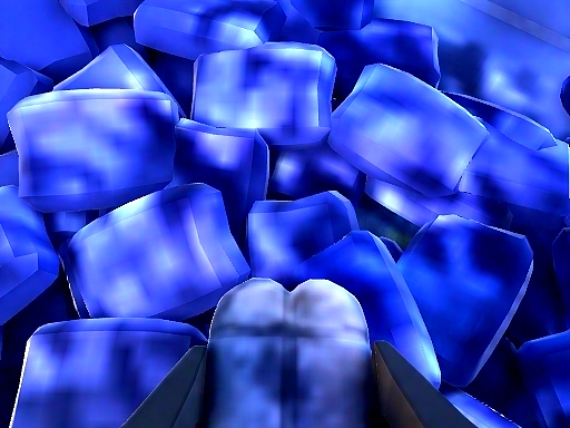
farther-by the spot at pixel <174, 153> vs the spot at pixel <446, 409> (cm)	8
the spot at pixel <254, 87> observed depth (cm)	17
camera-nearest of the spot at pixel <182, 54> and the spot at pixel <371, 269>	spot at pixel <371, 269>
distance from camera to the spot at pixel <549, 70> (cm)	21
